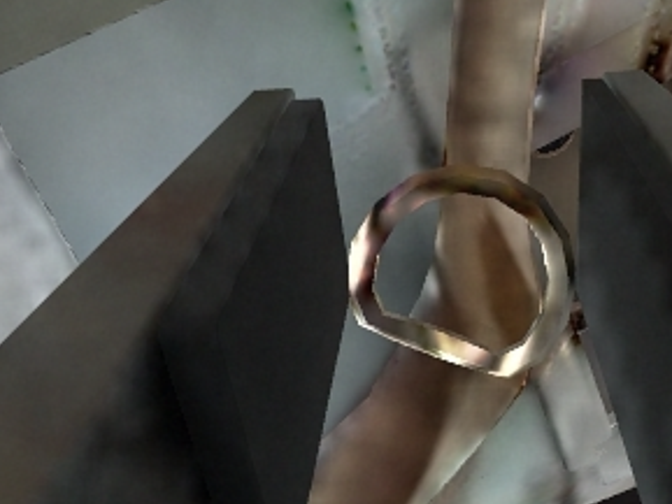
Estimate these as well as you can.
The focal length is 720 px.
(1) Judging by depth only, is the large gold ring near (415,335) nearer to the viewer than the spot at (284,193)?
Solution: no
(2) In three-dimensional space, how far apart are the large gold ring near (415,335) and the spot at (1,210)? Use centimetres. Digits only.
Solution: 4.9
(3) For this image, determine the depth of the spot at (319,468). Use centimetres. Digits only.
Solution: 13.7
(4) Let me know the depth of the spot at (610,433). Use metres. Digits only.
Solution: 0.127
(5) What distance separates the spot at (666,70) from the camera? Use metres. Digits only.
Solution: 0.115
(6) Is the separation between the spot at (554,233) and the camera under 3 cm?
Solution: no
